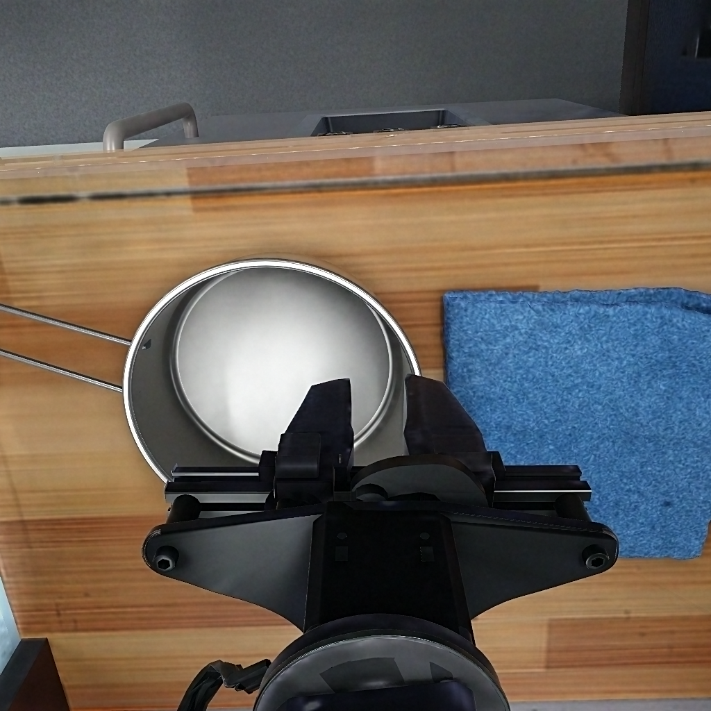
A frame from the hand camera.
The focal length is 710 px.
Q: Give me the depth of the surface at (682, 451). Report lengths in metres. Roughly is fine. Number only.
A: 0.27
Q: Next: depth of the surface at (3, 149) minus depth of the surface at (474, 409). Report lengths in metres. Roughly is fine. Number only.
A: 0.44
Q: How far does the camera sit from the surface at (355, 373) in metres? Roughly is fine. Number only.
A: 0.27
Q: Tell me how far into the scene the surface at (647, 383) sits, measured from the camera. Report lengths in metres. Roughly is fine. Number only.
A: 0.26
Q: How far does the surface at (489, 539) lie from the point of view of this shot in metres? Roughly is fine. Number only.
A: 0.15
Q: How far is the surface at (601, 432) from where the picture was taken in metres? Roughly is fine. Number only.
A: 0.27
